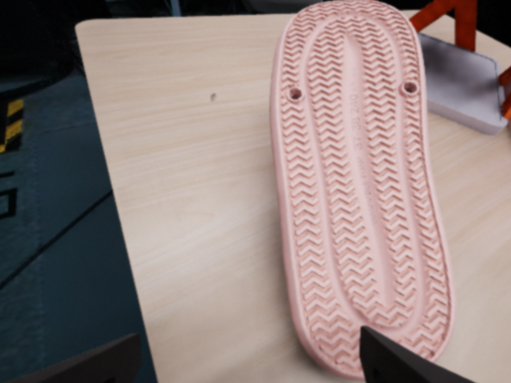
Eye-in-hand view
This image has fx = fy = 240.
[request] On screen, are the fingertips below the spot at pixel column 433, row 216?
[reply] yes
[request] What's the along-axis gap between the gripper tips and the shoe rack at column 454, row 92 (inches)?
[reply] 10.4in
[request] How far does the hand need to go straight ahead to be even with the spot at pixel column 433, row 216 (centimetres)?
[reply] 4.0cm
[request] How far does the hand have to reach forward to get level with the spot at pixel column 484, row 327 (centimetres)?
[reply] 6.0cm
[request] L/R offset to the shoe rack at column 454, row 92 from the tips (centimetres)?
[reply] 25.2cm right
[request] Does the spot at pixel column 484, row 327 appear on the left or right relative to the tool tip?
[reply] right
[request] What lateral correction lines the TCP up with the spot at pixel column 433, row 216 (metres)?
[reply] 0.095m right
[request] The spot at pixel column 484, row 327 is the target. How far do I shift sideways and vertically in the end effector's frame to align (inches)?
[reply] 5.9in right, 1.4in down
